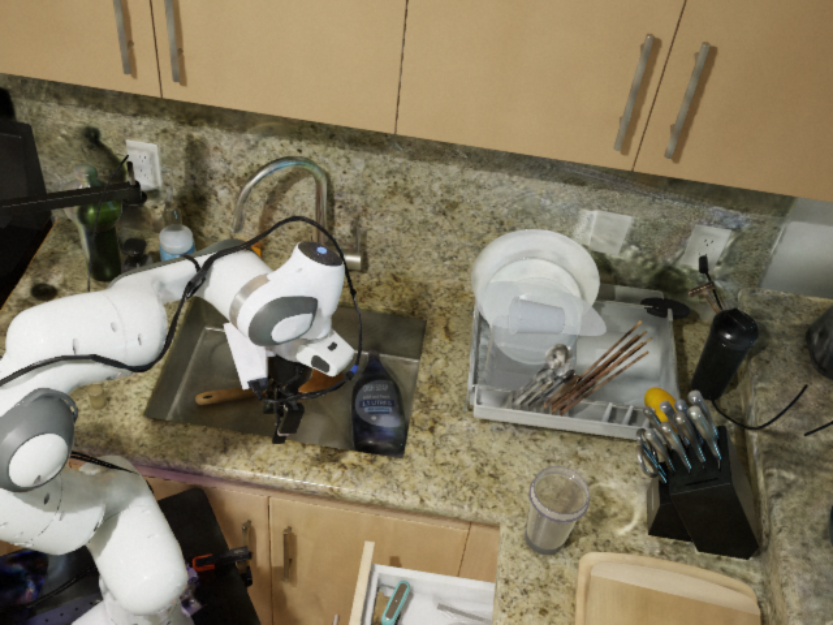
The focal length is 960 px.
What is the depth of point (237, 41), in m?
1.50
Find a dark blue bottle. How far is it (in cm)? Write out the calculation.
Location: (372, 389)
Edges: (351, 404), (403, 401)
Size in the image = √((403 − 351)² + (404 − 401)²) = 52 px
Physical size ≈ 11.2 cm
Depth = focal length × physical size / size in the image = 960 × 11.2 / 52 = 206.8 cm
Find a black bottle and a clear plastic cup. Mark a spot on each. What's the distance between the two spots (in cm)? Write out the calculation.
Black bottle: at (743, 330), depth ≈ 186.3 cm
Clear plastic cup: at (556, 492), depth ≈ 171.6 cm
Gap across the image ≈ 48.2 cm
Depth gap = 186.3 − 171.6 = 14.7 cm
Straight-line distance = √(gap across the image² + depth gap²) = √(48.2² + 14.7²) = 50.4 cm
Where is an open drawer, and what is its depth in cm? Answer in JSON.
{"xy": [458, 595], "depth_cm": 177.6}
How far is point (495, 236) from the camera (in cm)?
209.7
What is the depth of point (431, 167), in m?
1.99
